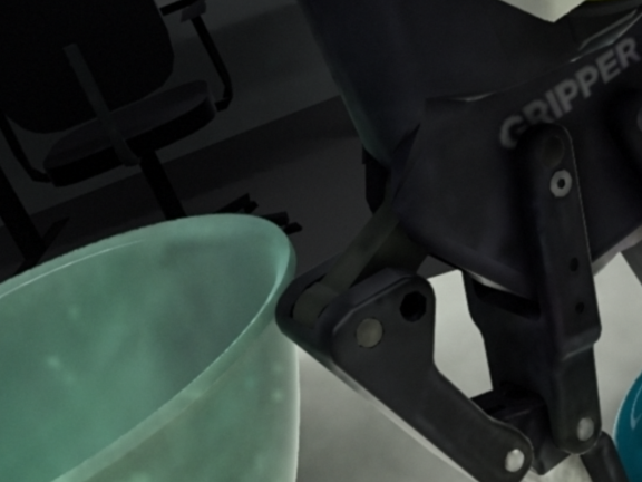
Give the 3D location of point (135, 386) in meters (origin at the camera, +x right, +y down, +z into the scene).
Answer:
(-0.066, 0.052, 0.369)

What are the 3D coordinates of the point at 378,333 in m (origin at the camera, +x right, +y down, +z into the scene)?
(0.011, 0.017, 0.185)

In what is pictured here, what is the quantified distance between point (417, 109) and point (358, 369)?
0.159ft

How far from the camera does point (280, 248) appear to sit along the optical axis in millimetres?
295

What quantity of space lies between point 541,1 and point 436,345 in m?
0.306

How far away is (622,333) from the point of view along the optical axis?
34.5cm

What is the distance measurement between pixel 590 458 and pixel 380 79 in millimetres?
100

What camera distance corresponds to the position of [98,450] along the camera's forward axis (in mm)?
368

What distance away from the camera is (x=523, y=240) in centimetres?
20.0

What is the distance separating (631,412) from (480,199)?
0.393 ft

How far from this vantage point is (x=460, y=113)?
18.8cm

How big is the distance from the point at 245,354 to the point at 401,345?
7.2cm

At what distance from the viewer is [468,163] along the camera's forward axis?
191 millimetres

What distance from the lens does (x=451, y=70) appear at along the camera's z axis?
0.172 metres

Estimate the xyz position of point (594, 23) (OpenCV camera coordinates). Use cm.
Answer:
(4.6, -3.6, 16.6)

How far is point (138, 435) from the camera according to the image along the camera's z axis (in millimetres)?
226

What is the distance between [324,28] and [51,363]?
0.224 meters

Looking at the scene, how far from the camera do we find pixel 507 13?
0.543 ft
